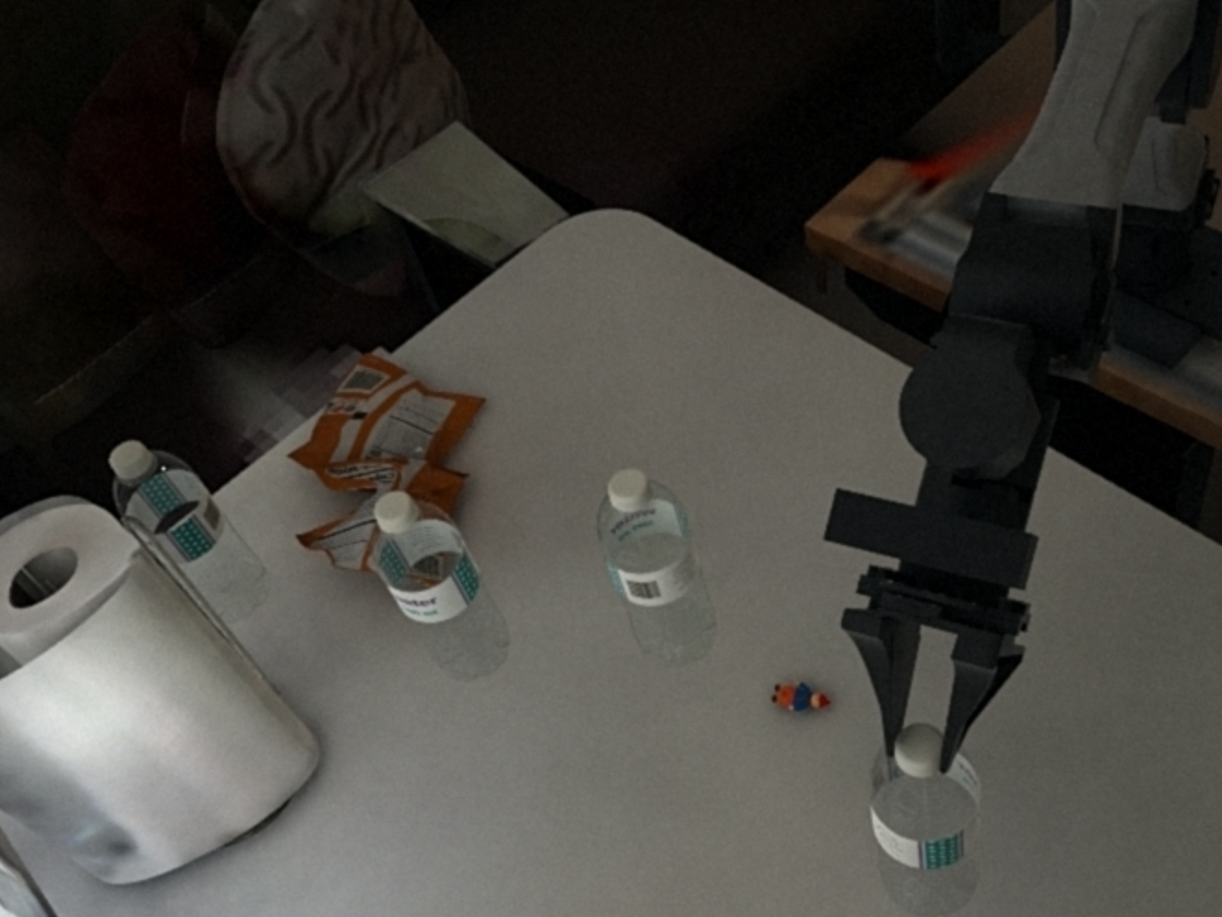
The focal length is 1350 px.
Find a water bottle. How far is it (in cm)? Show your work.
Pixel: (917, 829)
Opposite edges: (874, 831), (979, 831)
Size in pixels = 979 - 874 = 105 px
Real size ~ 6.0 cm
Distance = focal length * real size / size in pixels = 1350 * 6.0 / 105 = 77.1 cm
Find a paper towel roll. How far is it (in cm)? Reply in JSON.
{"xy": [39, 697], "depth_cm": 81.7}
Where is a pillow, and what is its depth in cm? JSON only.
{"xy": [304, 73], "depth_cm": 162.3}
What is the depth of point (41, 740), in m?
0.846
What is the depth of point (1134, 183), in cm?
99.5
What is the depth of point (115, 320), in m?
1.946
